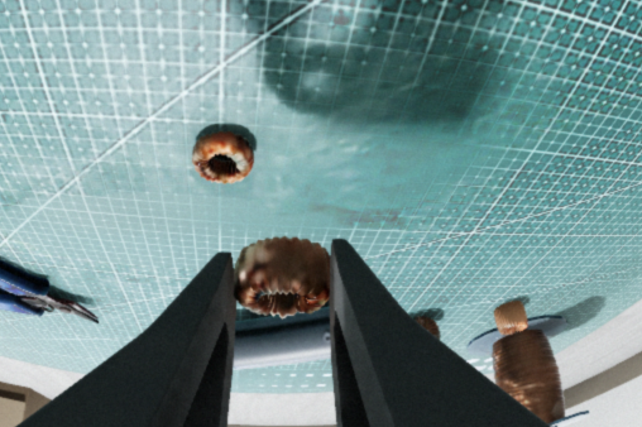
Input: Check whether the small copper wire coil at (x=228, y=173) sits less than 1.8 cm away from the jaw tips. True or false?
Output: False.
